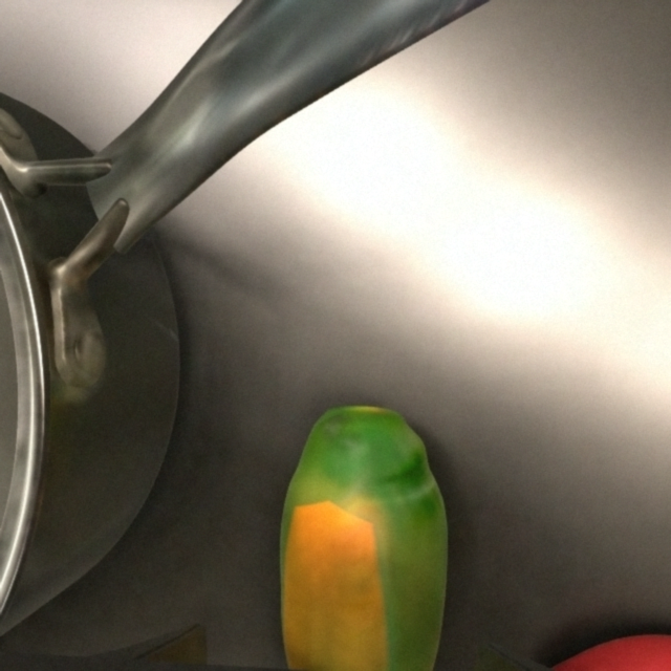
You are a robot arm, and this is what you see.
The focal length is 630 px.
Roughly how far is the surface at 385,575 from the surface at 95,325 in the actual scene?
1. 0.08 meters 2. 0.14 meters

1

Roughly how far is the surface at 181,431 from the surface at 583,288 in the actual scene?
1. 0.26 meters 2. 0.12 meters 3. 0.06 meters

2

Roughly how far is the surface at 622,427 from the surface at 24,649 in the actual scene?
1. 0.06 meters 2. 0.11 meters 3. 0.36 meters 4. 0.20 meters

4

